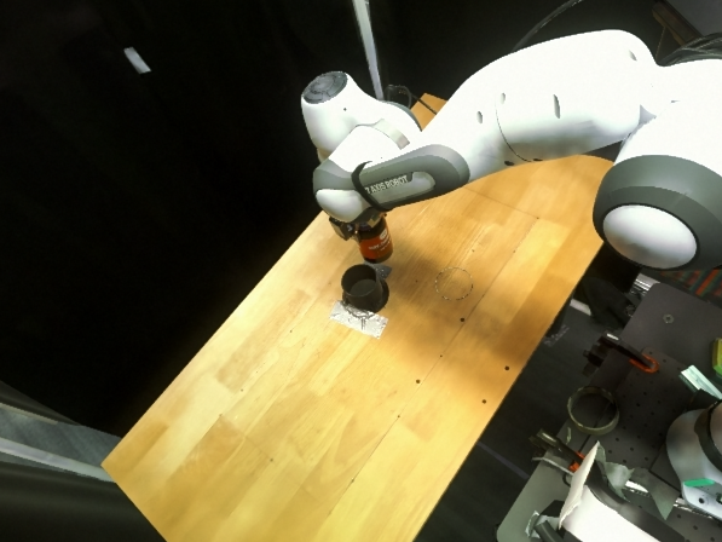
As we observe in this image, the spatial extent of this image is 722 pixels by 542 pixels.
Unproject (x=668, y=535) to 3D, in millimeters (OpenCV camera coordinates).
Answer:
(394, 338, 646)

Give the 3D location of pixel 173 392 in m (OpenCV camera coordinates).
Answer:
(-0.406, 0.263, 1.090)

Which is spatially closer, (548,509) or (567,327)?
(548,509)

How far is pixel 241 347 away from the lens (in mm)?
1111

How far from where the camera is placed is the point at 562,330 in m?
1.860

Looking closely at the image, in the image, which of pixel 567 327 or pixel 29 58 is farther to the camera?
pixel 567 327

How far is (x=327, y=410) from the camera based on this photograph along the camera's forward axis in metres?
1.005

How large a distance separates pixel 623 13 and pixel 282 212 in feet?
3.352

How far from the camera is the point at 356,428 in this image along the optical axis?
0.976 metres

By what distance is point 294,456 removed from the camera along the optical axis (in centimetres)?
97.3

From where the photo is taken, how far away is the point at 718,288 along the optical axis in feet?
5.314

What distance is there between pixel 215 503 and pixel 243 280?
0.696 m

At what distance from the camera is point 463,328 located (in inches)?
40.68

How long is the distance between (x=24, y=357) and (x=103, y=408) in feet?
1.130

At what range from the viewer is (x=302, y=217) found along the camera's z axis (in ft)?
5.477

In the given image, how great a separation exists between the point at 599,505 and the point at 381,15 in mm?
1200

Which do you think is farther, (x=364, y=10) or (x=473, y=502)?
(x=473, y=502)
